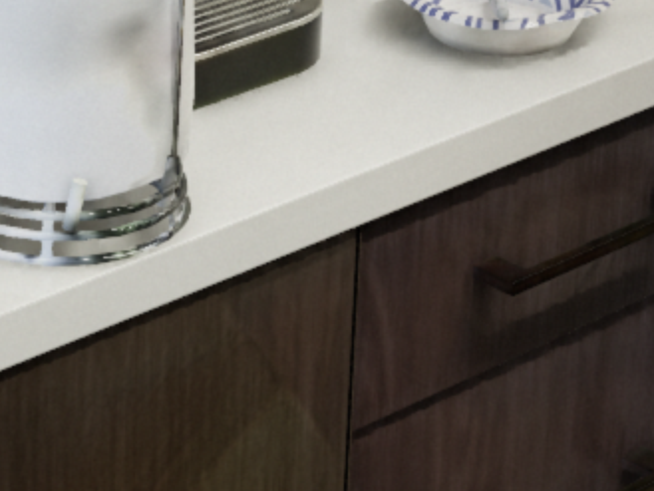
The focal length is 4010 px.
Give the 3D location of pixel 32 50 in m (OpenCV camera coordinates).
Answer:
(-0.177, -0.117, 2.406)

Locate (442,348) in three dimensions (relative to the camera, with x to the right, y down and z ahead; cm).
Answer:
(7.9, 7.1, 275.5)

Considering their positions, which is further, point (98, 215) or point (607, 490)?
point (607, 490)

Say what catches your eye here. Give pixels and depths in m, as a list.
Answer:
- paper towel roll (38, 4): 2.393 m
- paper towel holder (50, 215): 2.450 m

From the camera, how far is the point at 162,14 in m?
2.433

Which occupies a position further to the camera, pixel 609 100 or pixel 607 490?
pixel 607 490

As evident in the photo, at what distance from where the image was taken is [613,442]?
295.7 cm

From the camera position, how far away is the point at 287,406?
2642mm

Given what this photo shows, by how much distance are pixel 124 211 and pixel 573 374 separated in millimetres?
537

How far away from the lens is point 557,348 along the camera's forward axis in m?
2.866

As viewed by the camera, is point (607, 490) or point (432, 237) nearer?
point (432, 237)

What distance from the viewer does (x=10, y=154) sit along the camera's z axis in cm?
243.7

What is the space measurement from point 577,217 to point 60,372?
50.0cm

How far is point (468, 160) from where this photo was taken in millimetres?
2685

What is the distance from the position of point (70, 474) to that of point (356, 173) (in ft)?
0.916

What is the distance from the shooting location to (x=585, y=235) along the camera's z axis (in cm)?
283.4

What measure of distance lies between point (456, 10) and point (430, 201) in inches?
8.54

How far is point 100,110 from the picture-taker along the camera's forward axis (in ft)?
7.979
